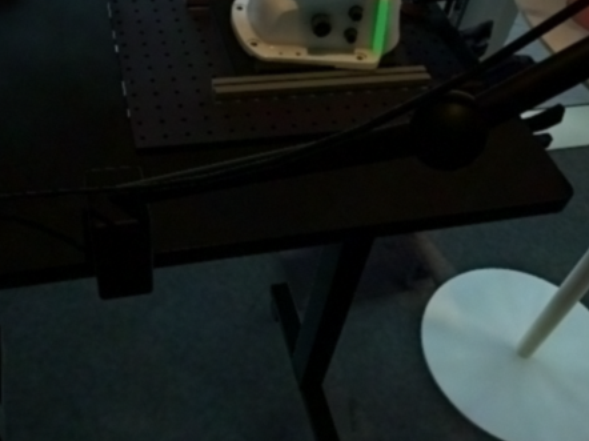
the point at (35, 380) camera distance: 5.4ft
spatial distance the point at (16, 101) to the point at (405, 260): 4.9ft
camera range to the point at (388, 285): 6.5ft
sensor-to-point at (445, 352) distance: 6.1ft
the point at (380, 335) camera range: 6.1ft
